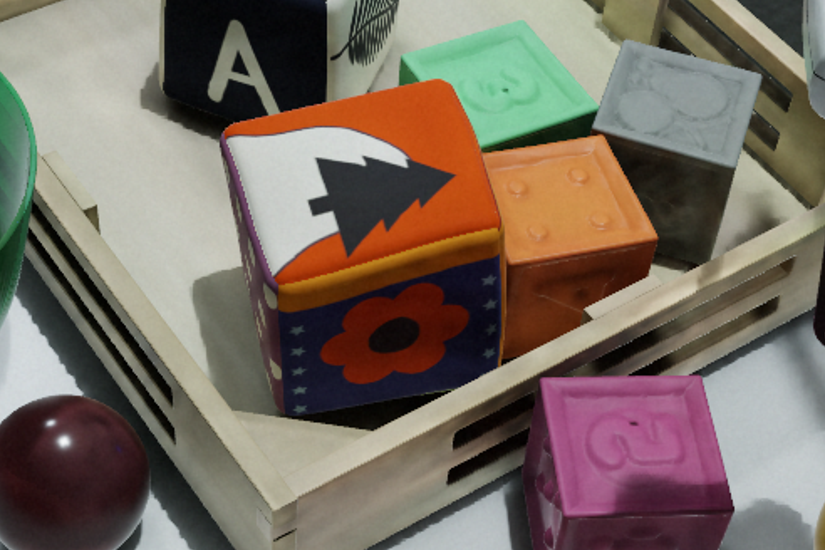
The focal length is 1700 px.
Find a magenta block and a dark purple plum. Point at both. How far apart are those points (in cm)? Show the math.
Magenta block: at (654, 440), depth ≈ 53.5 cm
Dark purple plum: at (81, 502), depth ≈ 51.8 cm
Gap across the image ≈ 17.8 cm
Depth gap = 53.5 - 51.8 = 1.7 cm
Total distance = √(gap across the image² + depth gap²) = √(17.8² + 1.7²) = 17.9 cm
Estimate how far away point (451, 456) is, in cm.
55.0
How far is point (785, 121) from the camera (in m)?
0.665
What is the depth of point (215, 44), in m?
0.638
